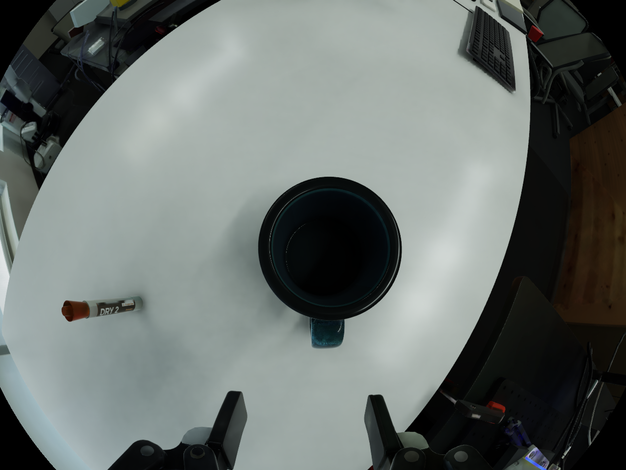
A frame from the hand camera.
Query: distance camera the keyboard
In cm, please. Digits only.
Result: 34.4
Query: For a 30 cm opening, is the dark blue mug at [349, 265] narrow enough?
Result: Yes.
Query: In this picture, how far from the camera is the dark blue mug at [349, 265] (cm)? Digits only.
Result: 24.1
